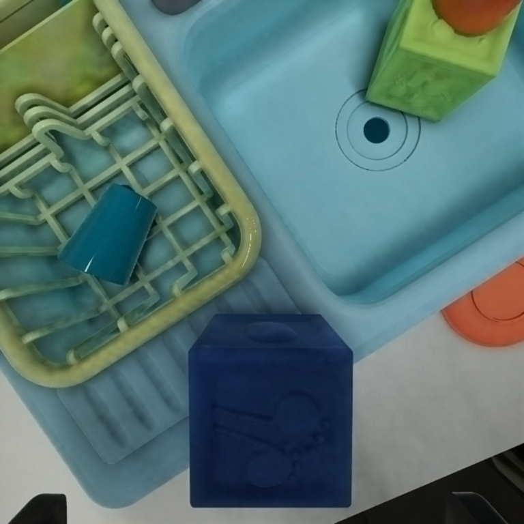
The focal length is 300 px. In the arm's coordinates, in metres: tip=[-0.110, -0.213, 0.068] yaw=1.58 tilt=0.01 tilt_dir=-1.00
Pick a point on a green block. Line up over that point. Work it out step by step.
Green block: pixel (405, 76)
Spot straight below the gripper: (259, 444)
Gap right in the image ≈ 0.084 m
Gap up in the image ≈ 0.166 m
Image right, in the arm's axes = (cos(yaw), sin(yaw)) = (cos(1.58), sin(1.58)) = (-0.009, 1.000)
Image up, in the arm's axes = (-sin(yaw), cos(yaw)) = (-1.000, -0.009)
Move = gap right × image right + gap up × image up = 0.084 × (-0.009, 1.000) + 0.166 × (-1.000, -0.009) = (-0.167, 0.083) m
New position = tip + move = (-0.110, -0.213) + (-0.167, 0.083) = (-0.277, -0.130) m
Distance to move = √((-0.167)² + 0.083²) = 0.186 m
Lined up to begin with (within 0.02 m)? 0.186 ≥ 0.02, so no
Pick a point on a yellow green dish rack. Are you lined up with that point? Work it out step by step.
Yellow green dish rack: pixel (80, 37)
Spot straight below the gripper: (259, 444)
Gap right in the image ≈ -0.095 m
Gap up in the image ≈ 0.175 m
Image right, in the arm's axes = (cos(yaw), sin(yaw)) = (cos(1.58), sin(1.58)) = (-0.009, 1.000)
Image up, in the arm's axes = (-sin(yaw), cos(yaw)) = (-1.000, -0.009)
Move = gap right × image right + gap up × image up = -0.095 × (-0.009, 1.000) + 0.175 × (-1.000, -0.009) = (-0.174, -0.097) m
New position = tip + move = (-0.110, -0.213) + (-0.174, -0.097) = (-0.284, -0.310) m
Distance to move = √((-0.174)² + (-0.097)²) = 0.199 m
Lined up (within 0.02 m)? 0.199 ≥ 0.02, so no
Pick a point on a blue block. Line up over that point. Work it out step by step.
Blue block: pixel (250, 363)
Spot straight below the gripper: (259, 444)
Gap right in the image ≈ -0.004 m
Gap up in the image ≈ 0.027 m
Image right, in the arm's axes = (cos(yaw), sin(yaw)) = (cos(1.58), sin(1.58)) = (-0.009, 1.000)
Image up, in the arm's axes = (-sin(yaw), cos(yaw)) = (-1.000, -0.009)
Move = gap right × image right + gap up × image up = -0.004 × (-0.009, 1.000) + 0.027 × (-1.000, -0.009) = (-0.027, -0.004) m
New position = tip + move = (-0.110, -0.213) + (-0.027, -0.004) = (-0.137, -0.217) m
Distance to move = √((-0.027)² + (-0.004)²) = 0.027 m
Lined up to begin with (within 0.02 m)? 0.027 ≥ 0.02, so no
